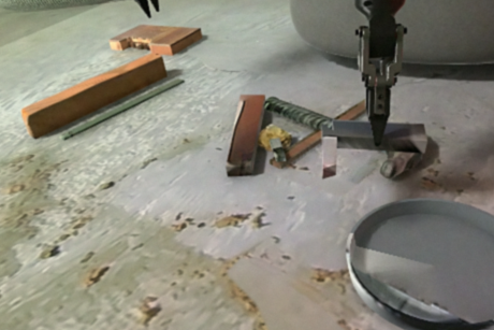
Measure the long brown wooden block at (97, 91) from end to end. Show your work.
Actual span ≈ 31.2 cm
Edge pixels: (25, 125), (163, 60)
Span in pixels = √((163 − 25)² + (125 − 60)²) = 153 px
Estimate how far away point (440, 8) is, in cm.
68.0
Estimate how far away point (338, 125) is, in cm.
50.4
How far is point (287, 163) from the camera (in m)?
0.644
